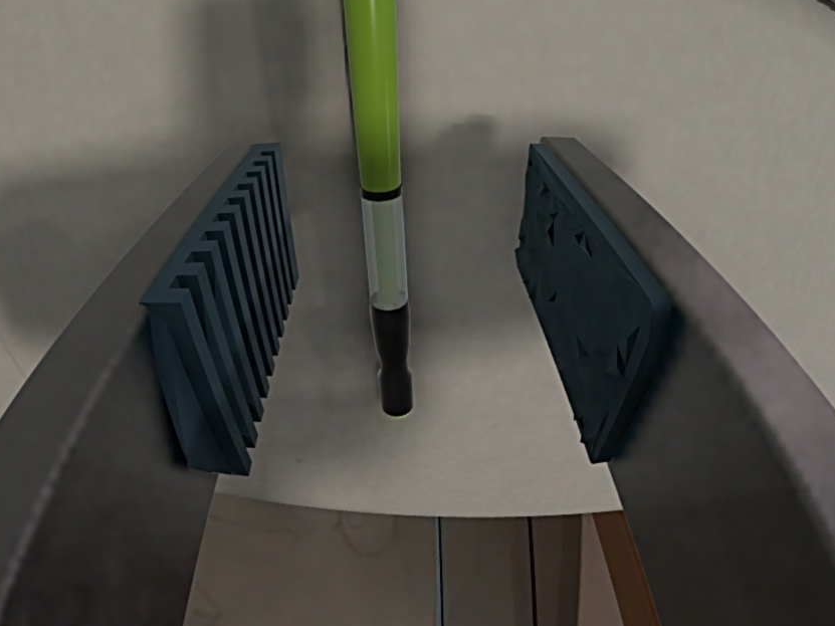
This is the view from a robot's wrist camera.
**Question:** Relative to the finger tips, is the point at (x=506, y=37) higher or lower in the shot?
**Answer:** higher

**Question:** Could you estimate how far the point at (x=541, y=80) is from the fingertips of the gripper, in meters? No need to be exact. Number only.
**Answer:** 0.05

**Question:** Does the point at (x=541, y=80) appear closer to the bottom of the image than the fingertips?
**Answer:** no

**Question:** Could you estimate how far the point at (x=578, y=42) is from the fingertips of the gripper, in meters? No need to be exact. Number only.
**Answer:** 0.05

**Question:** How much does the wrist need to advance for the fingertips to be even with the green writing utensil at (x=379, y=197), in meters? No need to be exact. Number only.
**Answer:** 0.02

